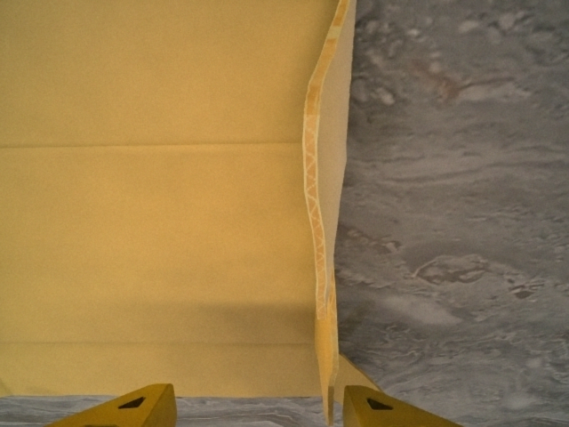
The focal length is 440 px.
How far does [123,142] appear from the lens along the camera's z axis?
0.099 metres

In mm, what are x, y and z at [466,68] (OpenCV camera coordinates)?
(36, -29, 88)

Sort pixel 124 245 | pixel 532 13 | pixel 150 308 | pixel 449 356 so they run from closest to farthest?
pixel 532 13
pixel 124 245
pixel 150 308
pixel 449 356

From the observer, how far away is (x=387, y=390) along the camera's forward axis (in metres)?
0.215

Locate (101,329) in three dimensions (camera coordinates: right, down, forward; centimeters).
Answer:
(-7.0, 4.5, 16.9)

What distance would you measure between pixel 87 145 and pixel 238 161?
0.114 feet

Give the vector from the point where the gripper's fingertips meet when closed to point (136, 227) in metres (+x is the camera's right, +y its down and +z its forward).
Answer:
(-0.035, -0.045, 0.004)

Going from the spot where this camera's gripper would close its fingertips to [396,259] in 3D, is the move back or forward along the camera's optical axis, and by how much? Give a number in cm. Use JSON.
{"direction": "forward", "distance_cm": 1.8}

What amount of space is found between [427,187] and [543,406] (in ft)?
0.598

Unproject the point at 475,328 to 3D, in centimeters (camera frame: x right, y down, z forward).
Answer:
(7.3, 4.4, 16.7)

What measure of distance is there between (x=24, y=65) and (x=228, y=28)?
42mm

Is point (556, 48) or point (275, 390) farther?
point (275, 390)

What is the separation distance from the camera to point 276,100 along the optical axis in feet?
0.297

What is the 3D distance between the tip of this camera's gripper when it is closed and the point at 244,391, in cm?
8.6

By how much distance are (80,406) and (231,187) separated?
20.3 centimetres

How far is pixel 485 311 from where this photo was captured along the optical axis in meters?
0.158

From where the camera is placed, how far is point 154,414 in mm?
100

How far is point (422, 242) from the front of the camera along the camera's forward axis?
5.09 inches

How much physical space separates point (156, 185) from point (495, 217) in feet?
0.298

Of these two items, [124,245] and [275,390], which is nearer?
[124,245]

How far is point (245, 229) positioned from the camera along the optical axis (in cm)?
12.1

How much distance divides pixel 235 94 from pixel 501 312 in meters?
0.127

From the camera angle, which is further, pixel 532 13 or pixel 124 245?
pixel 124 245

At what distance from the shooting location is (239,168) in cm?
10.4

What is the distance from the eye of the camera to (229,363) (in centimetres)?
18.4

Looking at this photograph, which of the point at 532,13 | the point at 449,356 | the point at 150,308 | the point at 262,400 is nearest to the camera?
the point at 532,13

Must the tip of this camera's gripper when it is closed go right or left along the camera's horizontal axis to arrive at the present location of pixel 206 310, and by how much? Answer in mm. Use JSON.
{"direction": "left", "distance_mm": 21}
